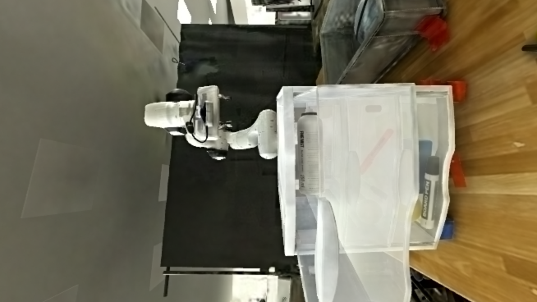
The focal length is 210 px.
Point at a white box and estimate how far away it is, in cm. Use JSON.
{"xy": [379, 184], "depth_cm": 15.1}
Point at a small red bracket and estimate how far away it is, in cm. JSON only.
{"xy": [434, 34], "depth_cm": 40.2}
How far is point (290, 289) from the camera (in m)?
1.263
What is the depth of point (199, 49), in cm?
156.4
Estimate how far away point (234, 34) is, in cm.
165.0
